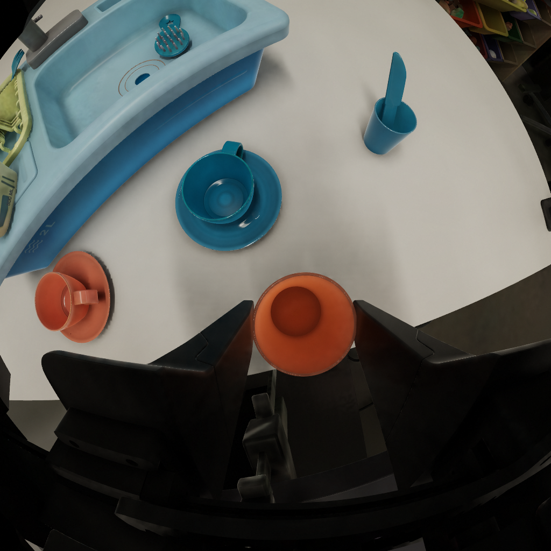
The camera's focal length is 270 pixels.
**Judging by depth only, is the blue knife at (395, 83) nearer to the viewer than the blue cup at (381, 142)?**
yes

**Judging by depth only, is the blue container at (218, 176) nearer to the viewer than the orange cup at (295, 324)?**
no

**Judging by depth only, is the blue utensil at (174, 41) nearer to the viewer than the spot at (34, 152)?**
no

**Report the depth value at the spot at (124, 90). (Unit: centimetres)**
Estimated at 20.8 centimetres.

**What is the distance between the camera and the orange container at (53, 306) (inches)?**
The orange container at (53, 306) sits about 8.7 inches away.

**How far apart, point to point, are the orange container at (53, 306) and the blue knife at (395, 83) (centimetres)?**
About 40.2 centimetres.

